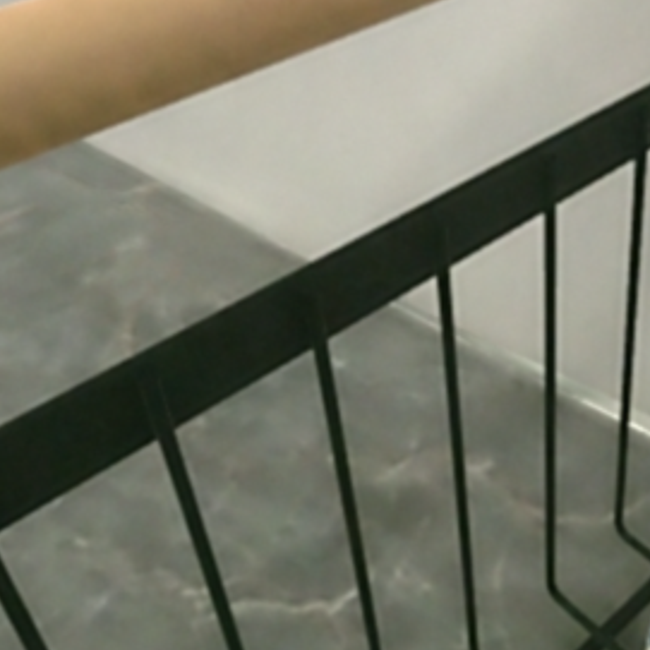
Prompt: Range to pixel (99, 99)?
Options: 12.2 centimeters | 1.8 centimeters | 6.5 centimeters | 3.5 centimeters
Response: 12.2 centimeters

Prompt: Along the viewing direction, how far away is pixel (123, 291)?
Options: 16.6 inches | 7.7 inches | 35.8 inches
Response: 16.6 inches

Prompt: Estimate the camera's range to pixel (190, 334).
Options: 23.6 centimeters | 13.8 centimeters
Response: 13.8 centimeters

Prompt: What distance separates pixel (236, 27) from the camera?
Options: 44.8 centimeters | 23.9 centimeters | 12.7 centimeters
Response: 12.7 centimeters

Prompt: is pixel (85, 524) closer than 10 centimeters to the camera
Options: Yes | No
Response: No

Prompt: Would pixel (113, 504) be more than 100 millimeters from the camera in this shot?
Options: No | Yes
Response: Yes

